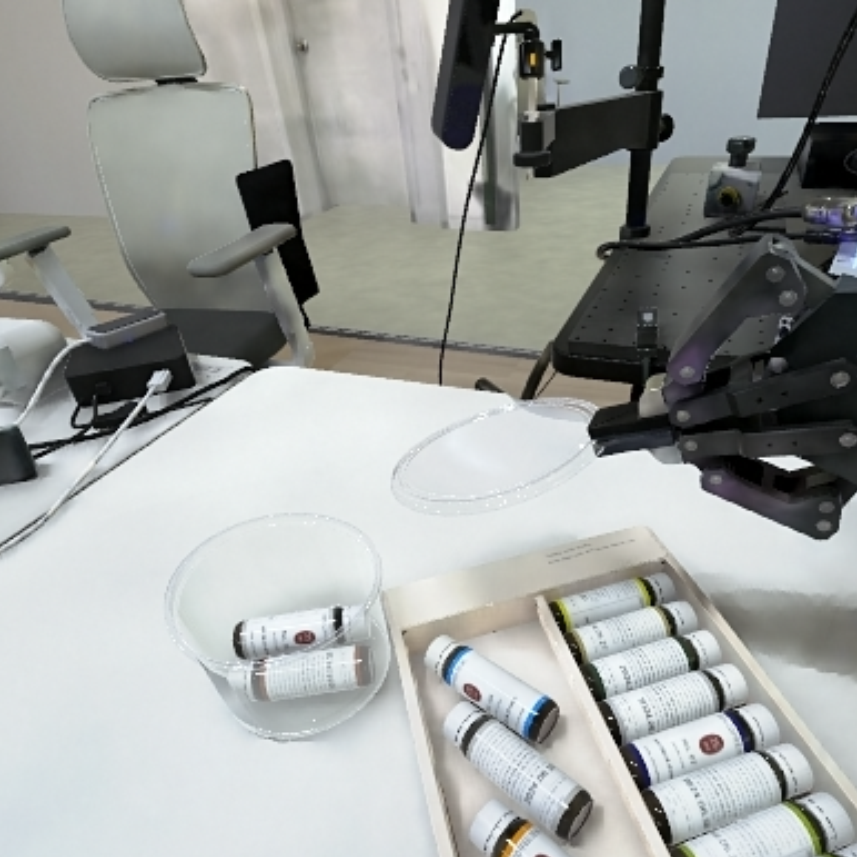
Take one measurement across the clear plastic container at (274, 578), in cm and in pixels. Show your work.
True size ≈ 12.9 cm
Edge pixels: (265, 515), (288, 739)
Apparent size = √((288 − 265)² + (739 − 515)²) = 225 px
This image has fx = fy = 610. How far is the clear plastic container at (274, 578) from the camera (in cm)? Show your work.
Distance = focal length × true size / apparent size = 610 × 12.9 / 225 = 35.0 cm
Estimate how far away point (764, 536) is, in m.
0.439
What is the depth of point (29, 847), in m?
0.298
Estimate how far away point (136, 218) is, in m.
1.617
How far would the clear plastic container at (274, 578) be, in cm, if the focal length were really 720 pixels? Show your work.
Distance = focal length × true size / apparent size = 720 × 12.9 / 225 = 41.3 cm
